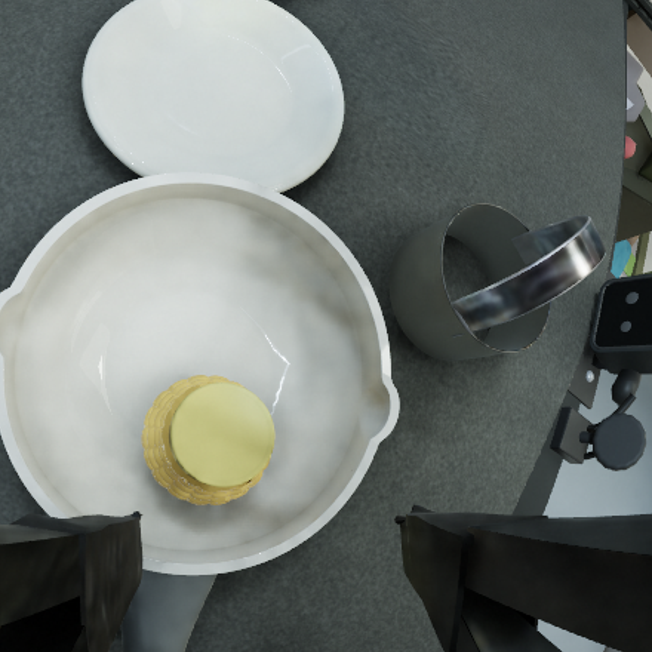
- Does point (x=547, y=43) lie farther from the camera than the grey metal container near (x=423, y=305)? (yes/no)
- Yes
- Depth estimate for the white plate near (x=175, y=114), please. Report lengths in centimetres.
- Roughly 16.1 centimetres
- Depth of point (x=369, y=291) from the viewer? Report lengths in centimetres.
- Roughly 14.5 centimetres
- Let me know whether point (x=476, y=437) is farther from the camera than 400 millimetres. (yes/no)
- No
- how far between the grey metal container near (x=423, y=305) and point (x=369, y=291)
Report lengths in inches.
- Roughly 1.3 inches
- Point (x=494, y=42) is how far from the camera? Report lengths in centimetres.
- Roughly 25.0 centimetres
